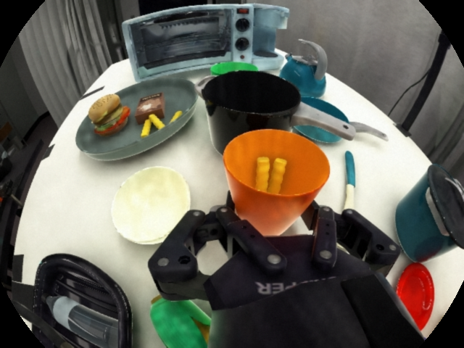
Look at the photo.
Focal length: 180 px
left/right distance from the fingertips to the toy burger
left by 254 mm
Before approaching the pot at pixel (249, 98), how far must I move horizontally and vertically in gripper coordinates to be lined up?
left by 12 mm and up by 109 mm
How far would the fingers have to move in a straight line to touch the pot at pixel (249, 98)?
163 mm
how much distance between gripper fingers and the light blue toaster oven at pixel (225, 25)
417 mm
